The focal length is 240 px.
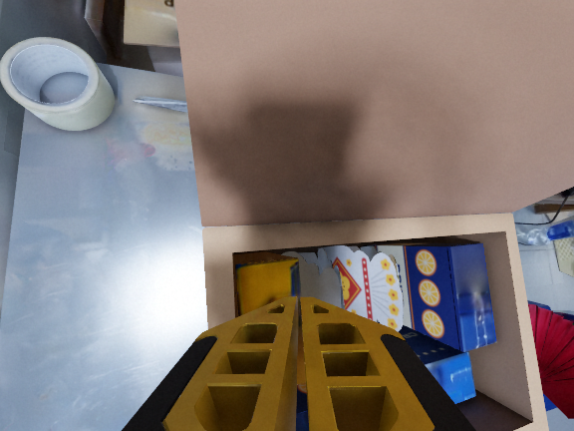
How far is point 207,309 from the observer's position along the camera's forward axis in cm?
17.1

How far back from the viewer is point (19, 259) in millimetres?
307

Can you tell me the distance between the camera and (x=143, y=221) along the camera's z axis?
348 millimetres

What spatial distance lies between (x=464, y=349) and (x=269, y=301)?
0.214 meters

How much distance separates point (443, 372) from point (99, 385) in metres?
0.412

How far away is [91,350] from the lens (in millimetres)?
314

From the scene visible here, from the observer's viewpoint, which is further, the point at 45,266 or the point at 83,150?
the point at 83,150

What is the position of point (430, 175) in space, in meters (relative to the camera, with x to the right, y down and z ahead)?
(0.092, -0.026, 0.155)

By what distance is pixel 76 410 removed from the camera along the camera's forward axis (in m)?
0.303

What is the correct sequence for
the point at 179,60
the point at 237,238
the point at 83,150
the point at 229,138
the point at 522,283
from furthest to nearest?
the point at 179,60 → the point at 83,150 → the point at 522,283 → the point at 237,238 → the point at 229,138

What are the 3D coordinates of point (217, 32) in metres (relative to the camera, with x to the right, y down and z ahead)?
(-0.018, -0.048, 0.065)

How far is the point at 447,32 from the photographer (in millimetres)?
73

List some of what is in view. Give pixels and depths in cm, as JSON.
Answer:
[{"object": "white tape roll", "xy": [33, 58], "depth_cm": 30.9}, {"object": "scissors", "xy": [142, 99], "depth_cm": 36.4}]

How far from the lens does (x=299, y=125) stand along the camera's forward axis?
0.326 feet

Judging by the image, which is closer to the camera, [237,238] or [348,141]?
[348,141]

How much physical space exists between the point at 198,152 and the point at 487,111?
5.09 inches

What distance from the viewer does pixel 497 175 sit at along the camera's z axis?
17.0 centimetres

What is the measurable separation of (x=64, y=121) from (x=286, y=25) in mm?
380
